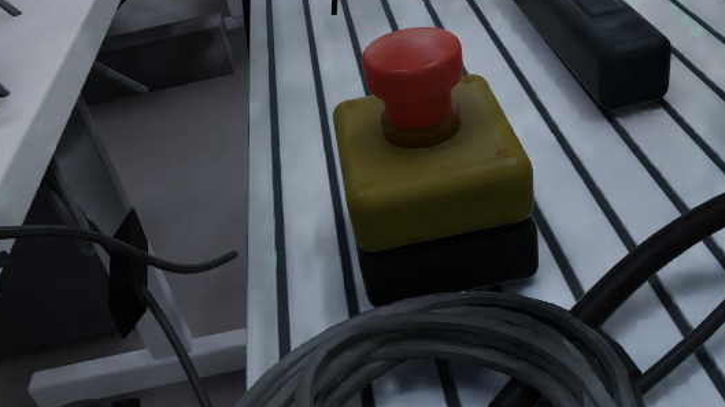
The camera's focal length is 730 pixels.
1. what's the real distance the black elongated box at column 561, row 3 to the emergency stop button at column 451, row 165
Answer in cm.
~19.7 centimeters
2. What's the z-distance of pixel column 409, row 39 from the camera (cm)?
~27.3 centimeters
3. How much distance separates the camera from the black elongated box at column 561, row 3 (cm)?
~42.0 centimeters
